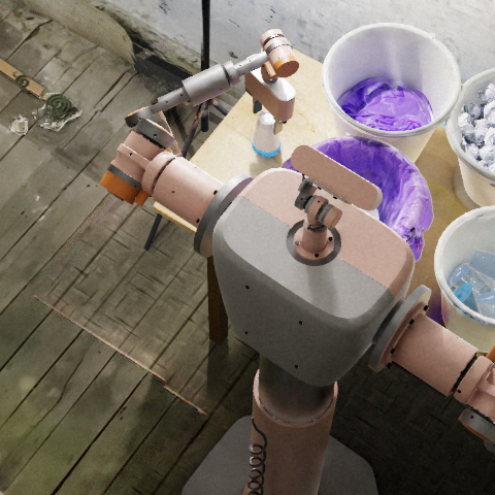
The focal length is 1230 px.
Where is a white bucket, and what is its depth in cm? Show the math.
Location: (364, 58)
Edges: (324, 64), (454, 108)
Span in pixels = sqrt((454 - 324)^2 + (108 - 64)^2) = 137 px
Physical span ≈ 30.5 cm
Distance = focal length * physical span / span in pixels = 1230 * 30.5 / 137 = 273.8 cm
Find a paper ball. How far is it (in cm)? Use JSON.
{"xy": [493, 112], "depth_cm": 270.6}
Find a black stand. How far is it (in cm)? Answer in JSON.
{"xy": [204, 113], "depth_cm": 353.1}
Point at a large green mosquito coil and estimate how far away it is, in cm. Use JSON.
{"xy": [60, 111], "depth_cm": 391.0}
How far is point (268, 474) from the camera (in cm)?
284.4
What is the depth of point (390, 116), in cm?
284.6
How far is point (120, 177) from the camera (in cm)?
222.2
